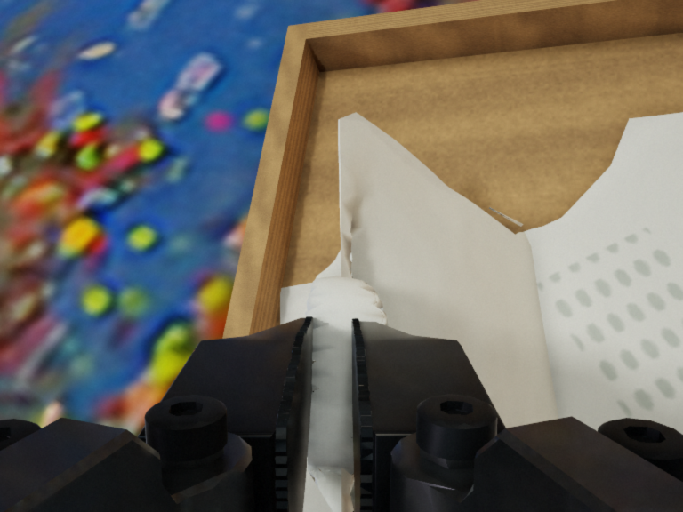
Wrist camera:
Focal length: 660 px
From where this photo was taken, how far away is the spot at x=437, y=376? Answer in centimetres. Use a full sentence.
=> Measured from the camera, the spot at x=437, y=376 is 7.1 cm away.
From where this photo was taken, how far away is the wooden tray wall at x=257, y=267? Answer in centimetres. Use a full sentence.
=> Measured from the camera, the wooden tray wall at x=257, y=267 is 19.7 cm away.
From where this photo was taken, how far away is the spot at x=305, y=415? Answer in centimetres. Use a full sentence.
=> Measured from the camera, the spot at x=305, y=415 is 8.8 cm away.
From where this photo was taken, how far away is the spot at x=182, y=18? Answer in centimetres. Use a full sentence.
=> Measured from the camera, the spot at x=182, y=18 is 30.5 cm away.
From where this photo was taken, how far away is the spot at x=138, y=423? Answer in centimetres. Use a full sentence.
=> Measured from the camera, the spot at x=138, y=423 is 21.1 cm away.
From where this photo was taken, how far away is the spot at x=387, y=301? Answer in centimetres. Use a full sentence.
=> Measured from the camera, the spot at x=387, y=301 is 13.5 cm away.
